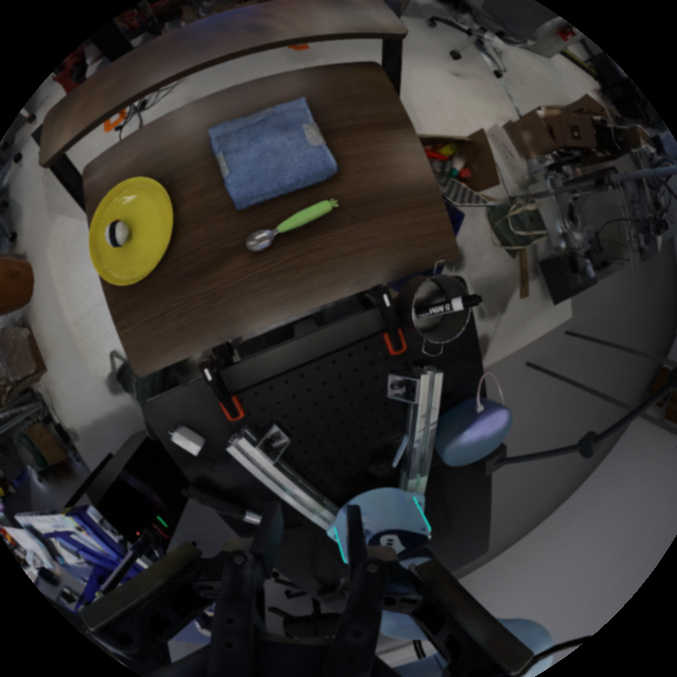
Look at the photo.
In this picture, how far from the camera is the yellow plate located at x=152, y=230?
A. 4.4 centimetres B. 8.7 centimetres C. 33.9 centimetres D. 17.2 centimetres

C. 33.9 centimetres

In this picture, how far from the camera is the white charger located at x=187, y=441?
A. 16.7 centimetres B. 36.5 centimetres

B. 36.5 centimetres

In this picture, how far from the camera is the blue towel located at x=261, y=155?
A. 18.7 centimetres B. 104.0 centimetres C. 33.1 centimetres D. 58.6 centimetres

C. 33.1 centimetres

In this picture, how far from the camera is the green handled spoon located at x=312, y=212?
A. 17.7 centimetres B. 36.6 centimetres C. 75.9 centimetres

B. 36.6 centimetres

In this picture, how far from the camera is the blue rounded case located at x=485, y=425?
A. 25.6 centimetres B. 36.6 centimetres

B. 36.6 centimetres

